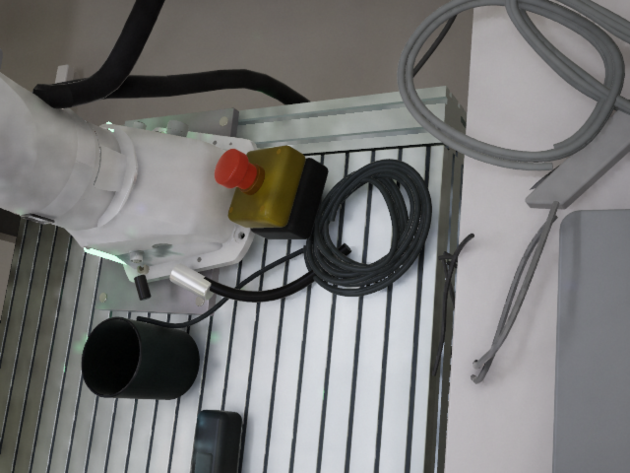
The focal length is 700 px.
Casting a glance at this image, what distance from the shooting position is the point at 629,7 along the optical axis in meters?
0.533

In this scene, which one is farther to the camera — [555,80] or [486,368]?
[555,80]

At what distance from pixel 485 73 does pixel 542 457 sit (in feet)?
0.989

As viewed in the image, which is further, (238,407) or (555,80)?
(238,407)

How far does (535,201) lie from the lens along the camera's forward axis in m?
0.516

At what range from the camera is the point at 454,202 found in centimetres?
72.2

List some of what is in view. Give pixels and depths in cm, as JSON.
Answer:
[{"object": "black tumbler", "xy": [169, 360], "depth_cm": 72.0}, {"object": "black elongated box", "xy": [224, 451], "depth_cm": 69.0}, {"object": "emergency stop button", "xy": [277, 194], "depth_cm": 66.9}]

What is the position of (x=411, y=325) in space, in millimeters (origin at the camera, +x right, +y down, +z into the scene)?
(92, 85, 665)

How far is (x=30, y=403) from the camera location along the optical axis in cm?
87.5

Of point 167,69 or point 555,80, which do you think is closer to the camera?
point 555,80

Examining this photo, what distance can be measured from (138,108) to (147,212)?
4.403ft

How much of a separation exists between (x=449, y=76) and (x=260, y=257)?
0.931 m

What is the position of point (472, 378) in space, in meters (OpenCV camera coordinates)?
(0.117, 0.106, 0.520)

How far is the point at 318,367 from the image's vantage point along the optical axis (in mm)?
700

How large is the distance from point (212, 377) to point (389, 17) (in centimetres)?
114.8

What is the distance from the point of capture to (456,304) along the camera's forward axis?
54.2 centimetres

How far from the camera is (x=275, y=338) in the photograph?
2.400ft

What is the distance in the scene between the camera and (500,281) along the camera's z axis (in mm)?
531
